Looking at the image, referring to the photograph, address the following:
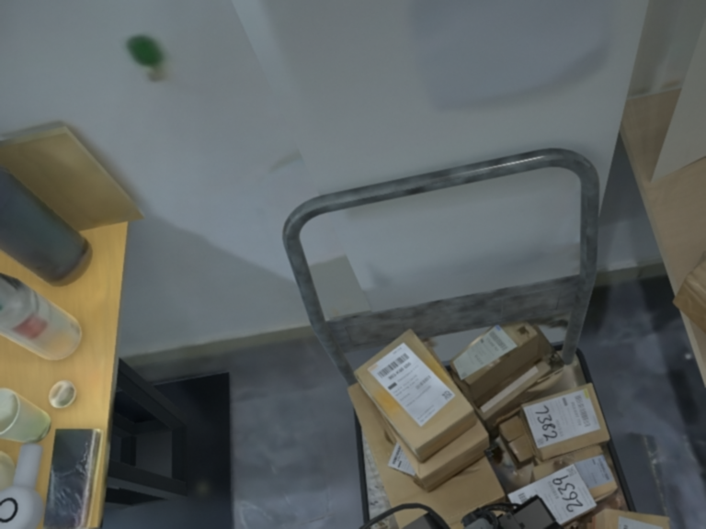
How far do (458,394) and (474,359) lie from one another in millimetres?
236

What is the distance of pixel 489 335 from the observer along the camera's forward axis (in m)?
1.367

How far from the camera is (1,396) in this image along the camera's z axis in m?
1.082

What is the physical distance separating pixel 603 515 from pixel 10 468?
36.17 inches

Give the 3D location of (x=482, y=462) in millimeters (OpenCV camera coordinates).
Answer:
(226, 347, 1268)

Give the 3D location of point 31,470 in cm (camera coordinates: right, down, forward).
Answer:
(-48.0, 30.8, 108.0)

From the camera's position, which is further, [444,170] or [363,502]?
[363,502]

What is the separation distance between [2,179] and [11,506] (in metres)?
0.472

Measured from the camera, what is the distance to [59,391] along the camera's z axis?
1150 mm

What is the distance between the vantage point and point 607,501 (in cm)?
142.3

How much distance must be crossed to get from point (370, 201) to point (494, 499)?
0.574 metres

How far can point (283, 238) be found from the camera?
109.7 centimetres

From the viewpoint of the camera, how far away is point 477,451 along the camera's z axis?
4.103ft

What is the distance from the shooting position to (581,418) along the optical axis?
1326 millimetres

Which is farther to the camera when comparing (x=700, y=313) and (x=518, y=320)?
(x=518, y=320)

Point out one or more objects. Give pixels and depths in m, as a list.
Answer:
- gray thermos flask [26,239]: 1.109 m
- gray hand trolley [346,332]: 1.308 m
- parcel [431,395]: 1.133 m
- bottle [50,321]: 1.105 m

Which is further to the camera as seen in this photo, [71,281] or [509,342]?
[509,342]

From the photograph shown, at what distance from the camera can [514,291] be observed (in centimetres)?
123.5
